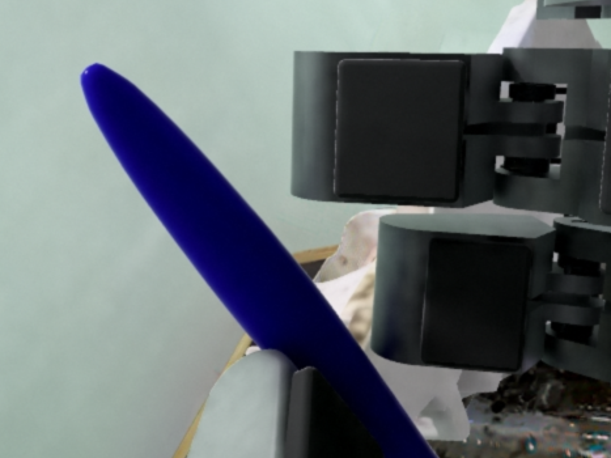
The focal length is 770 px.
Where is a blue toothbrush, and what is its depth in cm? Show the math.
Location: (140, 145)
Opposite edges: (229, 312), (295, 259)
Apparent span = √((295 - 229)² + (312 - 259)²) = 85 px
Actual span ≈ 1.3 cm
Distance = focal length × actual span / apparent span = 770 × 1.3 / 85 = 11.8 cm
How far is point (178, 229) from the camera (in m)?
0.116
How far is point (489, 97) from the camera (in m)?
0.116
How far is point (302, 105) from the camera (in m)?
0.118
